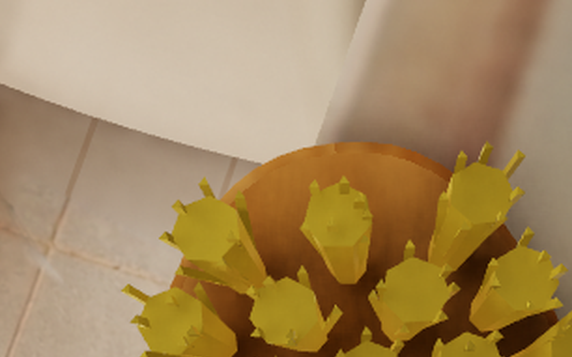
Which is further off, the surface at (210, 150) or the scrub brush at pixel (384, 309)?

Probably the surface at (210, 150).

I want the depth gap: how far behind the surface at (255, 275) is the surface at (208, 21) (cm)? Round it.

by 56 cm

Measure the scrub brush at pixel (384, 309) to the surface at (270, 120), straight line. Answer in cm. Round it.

Estimated: 85 cm.

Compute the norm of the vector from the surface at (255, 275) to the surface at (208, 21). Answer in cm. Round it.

Approximately 58 cm.

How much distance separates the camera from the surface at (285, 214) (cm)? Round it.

About 11 cm from the camera.

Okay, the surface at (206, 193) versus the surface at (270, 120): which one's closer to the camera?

The surface at (206, 193), it seems.

